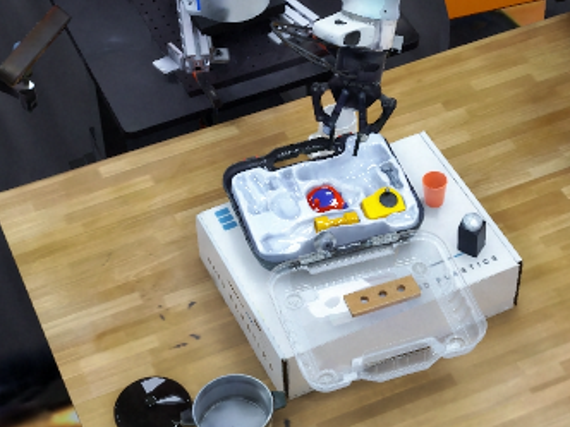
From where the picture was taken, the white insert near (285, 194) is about 8 feet away.
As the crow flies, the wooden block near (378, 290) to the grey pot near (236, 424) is 1 foot.
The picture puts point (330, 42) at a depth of 8 feet.
